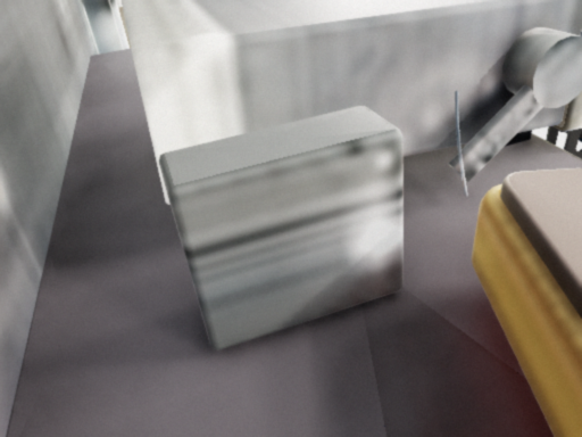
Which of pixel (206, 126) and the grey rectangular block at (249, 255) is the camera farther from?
pixel (206, 126)
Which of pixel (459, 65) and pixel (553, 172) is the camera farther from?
pixel (459, 65)
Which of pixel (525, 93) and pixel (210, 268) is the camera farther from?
pixel (525, 93)
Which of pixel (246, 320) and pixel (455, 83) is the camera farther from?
pixel (455, 83)
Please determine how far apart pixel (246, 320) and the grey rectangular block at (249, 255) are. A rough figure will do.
3 centimetres
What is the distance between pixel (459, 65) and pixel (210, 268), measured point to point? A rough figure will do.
18 centimetres
